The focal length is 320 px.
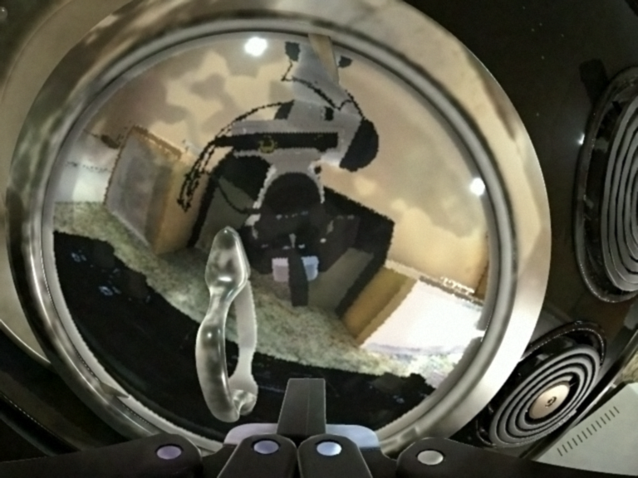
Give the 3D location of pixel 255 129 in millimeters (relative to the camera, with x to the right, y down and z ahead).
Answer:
(-24, -41, 115)

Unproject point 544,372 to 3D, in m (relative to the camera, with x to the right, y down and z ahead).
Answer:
(0.209, 0.123, 0.228)

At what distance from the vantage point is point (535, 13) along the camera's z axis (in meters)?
0.15

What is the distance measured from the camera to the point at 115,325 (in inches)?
5.58

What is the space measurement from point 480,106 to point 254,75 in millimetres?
91

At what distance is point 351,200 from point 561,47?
0.21 m

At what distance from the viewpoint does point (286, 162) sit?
118mm

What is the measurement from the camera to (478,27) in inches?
6.16

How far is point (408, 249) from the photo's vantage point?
0.13 m

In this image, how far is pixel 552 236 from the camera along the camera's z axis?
0.20m

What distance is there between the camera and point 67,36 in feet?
0.44

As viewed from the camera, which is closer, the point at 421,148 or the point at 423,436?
the point at 421,148

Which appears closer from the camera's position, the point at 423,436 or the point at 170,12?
the point at 170,12

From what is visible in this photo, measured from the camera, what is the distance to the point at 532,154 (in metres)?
0.12

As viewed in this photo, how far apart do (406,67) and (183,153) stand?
94 millimetres

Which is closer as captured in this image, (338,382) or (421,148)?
(421,148)

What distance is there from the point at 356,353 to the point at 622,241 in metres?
0.25
